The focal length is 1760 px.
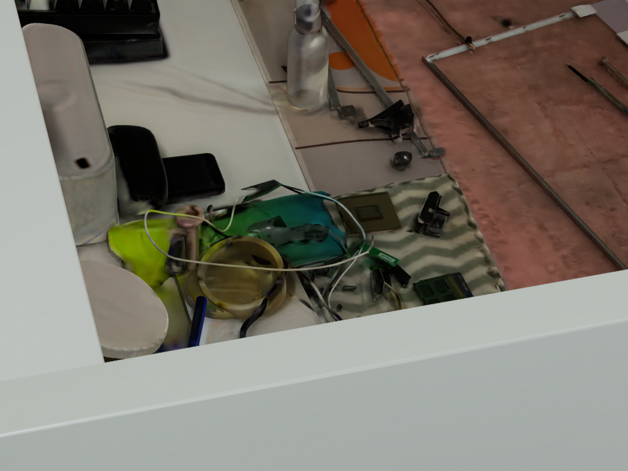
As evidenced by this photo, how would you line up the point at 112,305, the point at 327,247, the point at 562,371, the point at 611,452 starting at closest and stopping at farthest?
the point at 562,371, the point at 611,452, the point at 112,305, the point at 327,247

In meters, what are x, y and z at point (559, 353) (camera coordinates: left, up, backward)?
(-0.063, -0.030, -0.455)

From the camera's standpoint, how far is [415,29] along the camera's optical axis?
141.1 centimetres

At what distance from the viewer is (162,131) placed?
51.98 inches

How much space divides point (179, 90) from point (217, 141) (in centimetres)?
6.8

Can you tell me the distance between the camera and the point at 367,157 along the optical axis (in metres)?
1.301

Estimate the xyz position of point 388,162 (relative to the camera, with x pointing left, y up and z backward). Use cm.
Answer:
(-5.5, 5.4, -129.7)

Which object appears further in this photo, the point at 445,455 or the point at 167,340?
the point at 167,340

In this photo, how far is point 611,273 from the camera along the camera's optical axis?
46.6cm

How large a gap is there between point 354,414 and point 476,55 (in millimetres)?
964

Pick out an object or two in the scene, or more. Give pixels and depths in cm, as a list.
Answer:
- clear bottle (311, 96): 132.6 cm
- black rounded block (158, 181): 122.8 cm

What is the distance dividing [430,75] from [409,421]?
93.0 cm

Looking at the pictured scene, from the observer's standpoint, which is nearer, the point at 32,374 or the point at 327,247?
the point at 32,374

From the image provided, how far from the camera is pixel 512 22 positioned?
1.420m

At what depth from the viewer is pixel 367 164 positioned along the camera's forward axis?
1.295m

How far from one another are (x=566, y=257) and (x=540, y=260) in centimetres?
1.9

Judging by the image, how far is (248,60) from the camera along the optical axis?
1.387 metres

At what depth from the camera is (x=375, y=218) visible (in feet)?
4.058
